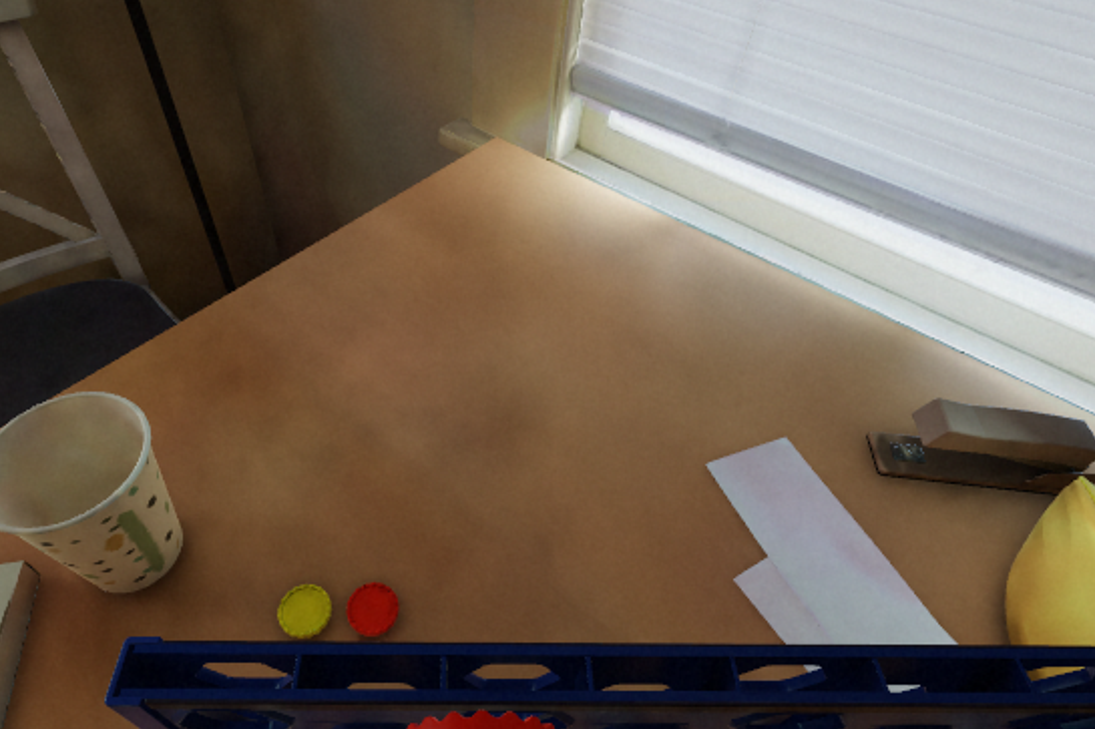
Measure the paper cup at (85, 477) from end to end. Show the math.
True size ≈ 12.1 cm
Endpoints: (0, 429), (182, 532)
Size in the image = √((182 − 0)² + (532 − 429)²) = 209 px
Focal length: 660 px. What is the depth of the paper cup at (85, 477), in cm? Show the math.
Distance = focal length × true size / size in the image = 660 × 12.1 / 209 = 38.2 cm
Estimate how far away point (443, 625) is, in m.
0.406
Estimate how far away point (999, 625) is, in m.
0.410
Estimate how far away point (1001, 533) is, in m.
0.451
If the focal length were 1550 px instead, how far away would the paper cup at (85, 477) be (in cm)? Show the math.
Distance = focal length × true size / size in the image = 1550 × 12.1 / 209 = 89.7 cm
